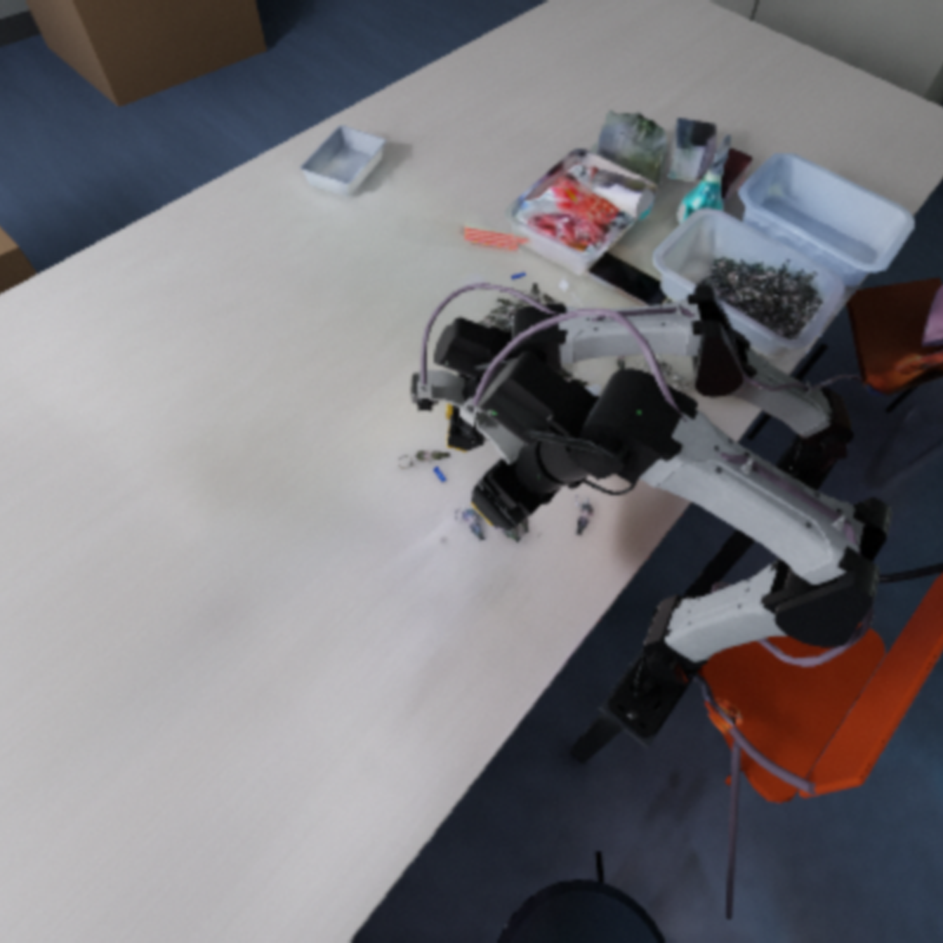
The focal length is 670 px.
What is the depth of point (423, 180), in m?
1.486
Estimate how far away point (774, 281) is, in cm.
136.2
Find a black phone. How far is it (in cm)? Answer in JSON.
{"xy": [630, 286], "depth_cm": 135.0}
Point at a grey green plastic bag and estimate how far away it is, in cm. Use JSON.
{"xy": [647, 149], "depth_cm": 145.3}
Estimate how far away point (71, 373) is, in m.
1.144
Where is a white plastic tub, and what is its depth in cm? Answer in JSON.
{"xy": [694, 234], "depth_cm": 137.1}
